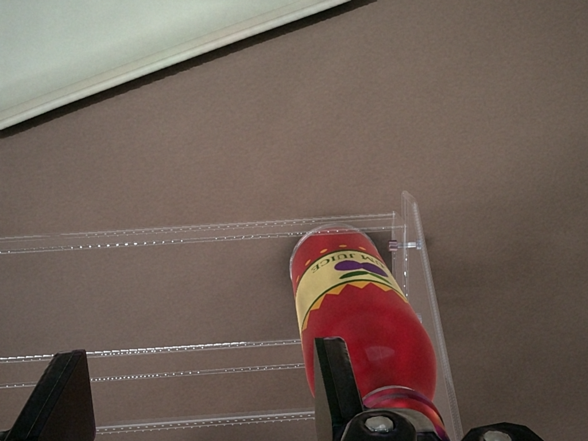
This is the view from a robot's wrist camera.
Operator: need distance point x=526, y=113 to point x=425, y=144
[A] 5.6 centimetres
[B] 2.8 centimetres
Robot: A
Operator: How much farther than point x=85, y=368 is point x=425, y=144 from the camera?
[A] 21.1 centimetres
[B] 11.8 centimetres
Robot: A
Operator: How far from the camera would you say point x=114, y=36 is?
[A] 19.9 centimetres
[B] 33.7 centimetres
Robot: B
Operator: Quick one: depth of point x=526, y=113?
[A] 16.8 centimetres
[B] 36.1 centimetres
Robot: B
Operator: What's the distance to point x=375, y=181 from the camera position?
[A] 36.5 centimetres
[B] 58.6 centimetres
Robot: A
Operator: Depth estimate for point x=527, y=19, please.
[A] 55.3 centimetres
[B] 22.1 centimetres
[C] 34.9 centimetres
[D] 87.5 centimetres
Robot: C
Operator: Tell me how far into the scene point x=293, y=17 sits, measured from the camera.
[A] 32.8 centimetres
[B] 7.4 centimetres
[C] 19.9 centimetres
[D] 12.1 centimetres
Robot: A
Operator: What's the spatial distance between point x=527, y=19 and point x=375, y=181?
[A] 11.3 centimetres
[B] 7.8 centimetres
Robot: A
